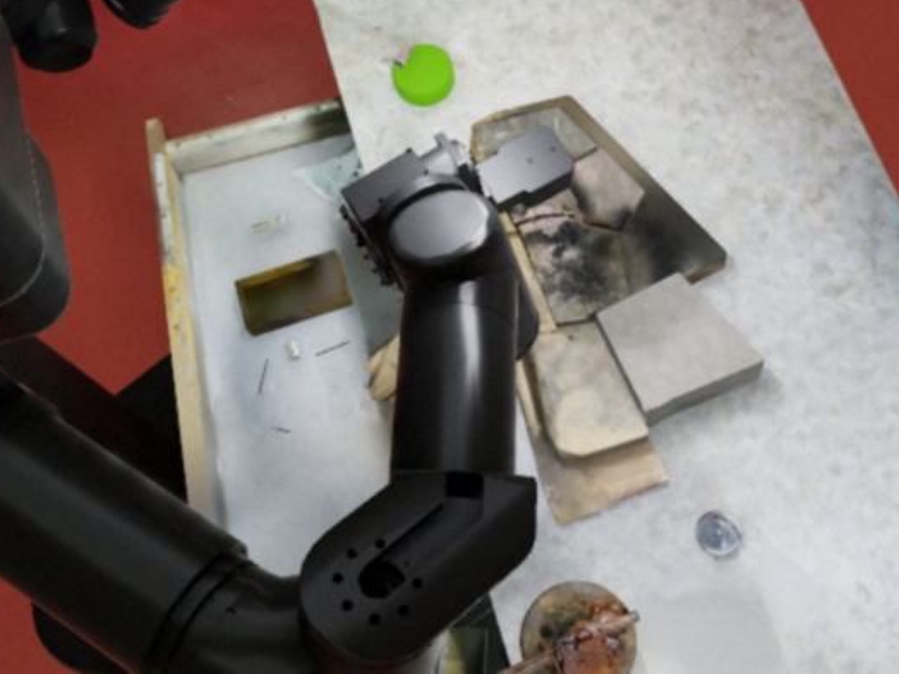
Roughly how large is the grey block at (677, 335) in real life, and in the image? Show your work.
Actual size: about 11.3 cm
Opposite edges: (652, 285), (709, 399)
Size in pixels = sqrt((709 - 652)^2 + (399 - 285)^2) = 127 px
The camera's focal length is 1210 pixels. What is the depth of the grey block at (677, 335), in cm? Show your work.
Depth = focal length * actual size / size in pixels = 1210 * 11.3 / 127 = 107.7 cm
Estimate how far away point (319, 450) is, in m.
1.33
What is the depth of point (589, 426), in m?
1.05
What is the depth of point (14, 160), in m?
0.81
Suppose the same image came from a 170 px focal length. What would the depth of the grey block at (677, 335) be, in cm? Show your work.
Depth = focal length * actual size / size in pixels = 170 * 11.3 / 127 = 15.1 cm
